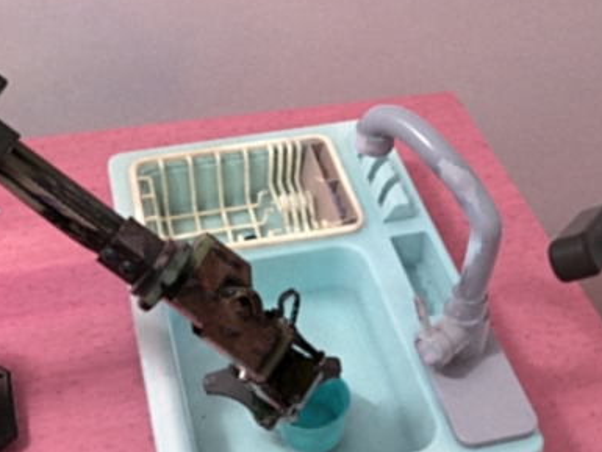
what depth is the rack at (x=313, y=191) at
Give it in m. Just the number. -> 0.984
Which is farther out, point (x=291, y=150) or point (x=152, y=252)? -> point (x=291, y=150)
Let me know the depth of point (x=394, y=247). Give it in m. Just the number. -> 0.921
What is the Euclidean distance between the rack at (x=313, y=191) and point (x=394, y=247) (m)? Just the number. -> 0.110
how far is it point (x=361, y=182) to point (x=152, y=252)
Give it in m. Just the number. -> 0.392
